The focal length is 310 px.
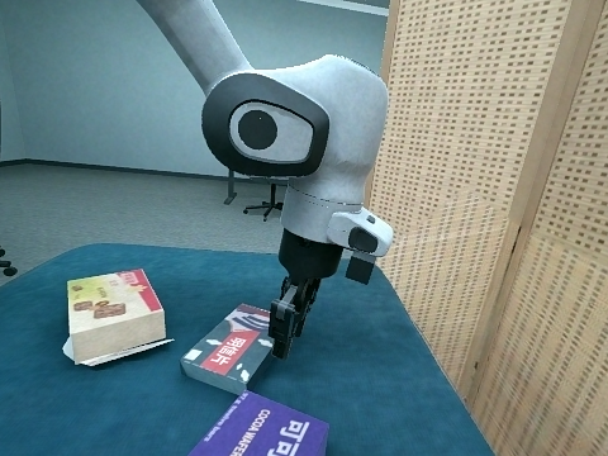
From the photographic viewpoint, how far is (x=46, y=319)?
1.624ft

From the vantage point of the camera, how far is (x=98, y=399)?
365 mm

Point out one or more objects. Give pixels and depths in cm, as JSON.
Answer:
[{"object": "postcard box", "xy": [224, 354], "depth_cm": 41.0}]

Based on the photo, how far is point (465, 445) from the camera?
32.5 centimetres

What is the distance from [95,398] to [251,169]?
0.315 metres

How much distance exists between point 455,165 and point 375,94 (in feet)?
2.140

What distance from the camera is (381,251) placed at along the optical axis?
12.38 inches

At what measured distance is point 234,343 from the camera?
43.0 centimetres

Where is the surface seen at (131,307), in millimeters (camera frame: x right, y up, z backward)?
(-238, -111, -457)

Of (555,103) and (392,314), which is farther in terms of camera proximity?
(555,103)

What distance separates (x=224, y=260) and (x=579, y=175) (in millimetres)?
779

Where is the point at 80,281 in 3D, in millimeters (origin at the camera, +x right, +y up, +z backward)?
(-342, -83, -514)

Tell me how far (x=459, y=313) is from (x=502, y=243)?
248 mm

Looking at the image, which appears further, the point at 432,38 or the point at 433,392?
the point at 432,38

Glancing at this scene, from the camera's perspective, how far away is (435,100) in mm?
846

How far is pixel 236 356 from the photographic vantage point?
0.407m

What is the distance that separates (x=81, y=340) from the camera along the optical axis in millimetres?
406
